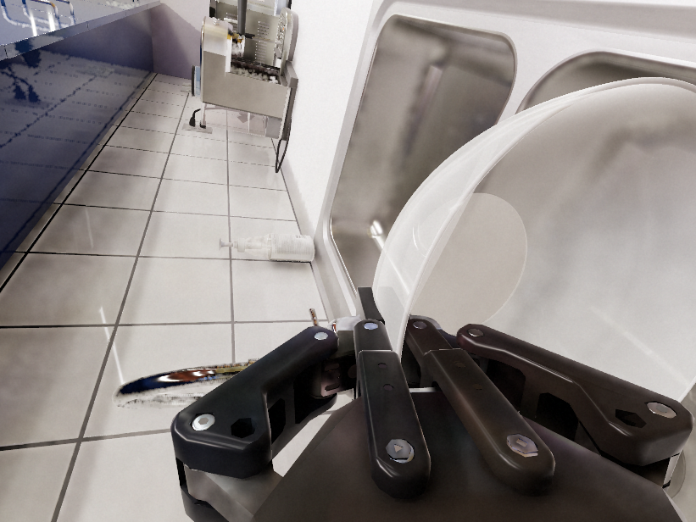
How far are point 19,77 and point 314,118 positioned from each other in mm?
628

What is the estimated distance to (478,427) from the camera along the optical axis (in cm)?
7.6

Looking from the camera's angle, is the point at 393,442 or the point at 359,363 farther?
the point at 359,363

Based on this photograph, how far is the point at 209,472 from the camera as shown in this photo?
0.245 feet

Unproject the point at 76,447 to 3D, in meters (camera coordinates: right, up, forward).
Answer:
(-0.359, -0.245, 0.428)

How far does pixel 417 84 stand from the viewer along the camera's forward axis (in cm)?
63.1

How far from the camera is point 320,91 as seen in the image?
2.844ft

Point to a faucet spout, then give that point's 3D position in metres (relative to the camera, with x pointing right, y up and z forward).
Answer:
[122, 397], at (-0.203, -0.122, 0.292)

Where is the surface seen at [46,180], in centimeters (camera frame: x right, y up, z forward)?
(-71.7, 19.1, 75.6)

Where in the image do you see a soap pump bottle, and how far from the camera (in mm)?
(284, 252), 801 mm

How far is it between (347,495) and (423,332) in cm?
6.4

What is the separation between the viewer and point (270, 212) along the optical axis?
40.61 inches

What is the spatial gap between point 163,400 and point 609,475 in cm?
44.4

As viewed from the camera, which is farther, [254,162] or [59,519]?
[254,162]

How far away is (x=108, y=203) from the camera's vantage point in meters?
0.85

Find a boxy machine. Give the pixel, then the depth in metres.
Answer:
(229,103), 1.089 metres

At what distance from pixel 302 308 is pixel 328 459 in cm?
67.7

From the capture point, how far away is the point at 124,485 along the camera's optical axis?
0.41 meters

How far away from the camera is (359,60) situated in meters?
0.62

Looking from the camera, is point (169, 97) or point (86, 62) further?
point (169, 97)
